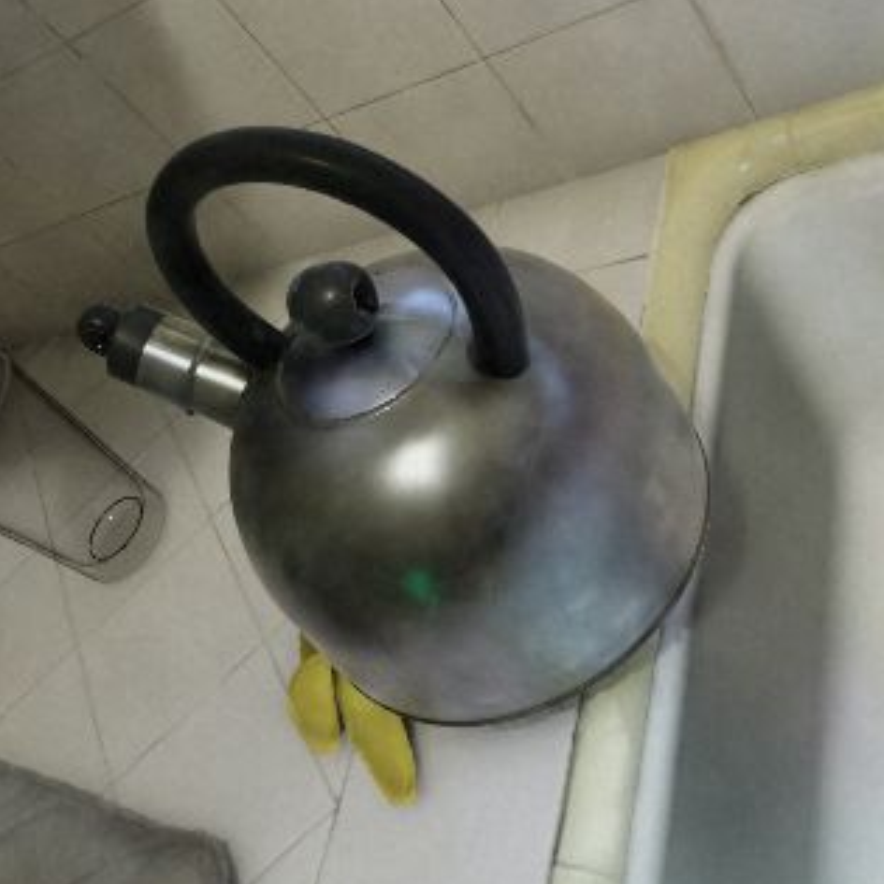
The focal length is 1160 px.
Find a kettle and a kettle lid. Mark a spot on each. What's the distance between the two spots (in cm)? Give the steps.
Kettle: pixel (576, 526), depth ≈ 40.8 cm
Kettle lid: pixel (374, 357), depth ≈ 42.1 cm
Difference across the image ≈ 9.3 cm
Depth difference = 42.1 - 40.8 = 1.3 cm
Distance = √(difference across the image² + depth difference²) = √(9.3² + 1.3²) = 9.4 cm
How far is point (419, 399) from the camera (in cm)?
40.9
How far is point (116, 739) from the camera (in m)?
0.610
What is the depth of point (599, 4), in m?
0.554
